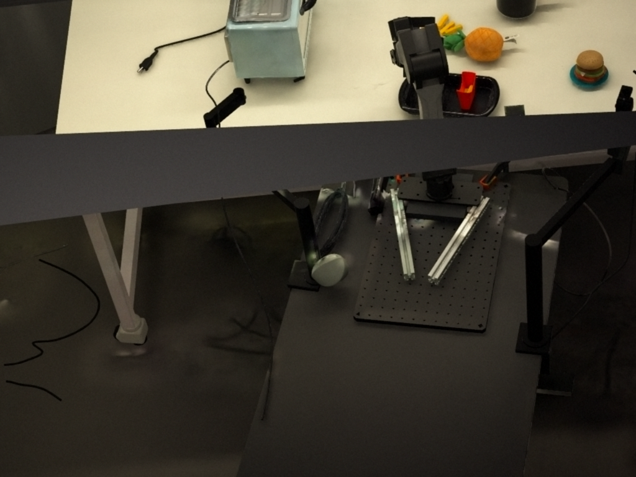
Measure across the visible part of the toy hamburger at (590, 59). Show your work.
Real size ≈ 6.6 cm
Edge pixels: (577, 59), (603, 59)
Size in pixels = 603 - 577 = 26 px
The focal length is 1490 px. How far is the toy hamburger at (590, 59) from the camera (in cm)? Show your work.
Depth = focal length * real size / size in pixels = 1490 * 6.6 / 26 = 378.2 cm
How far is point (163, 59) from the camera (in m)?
4.08
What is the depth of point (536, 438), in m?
4.07
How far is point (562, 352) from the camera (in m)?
4.24
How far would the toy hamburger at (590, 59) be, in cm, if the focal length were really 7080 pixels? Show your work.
Depth = focal length * real size / size in pixels = 7080 * 6.6 / 26 = 1797.2 cm
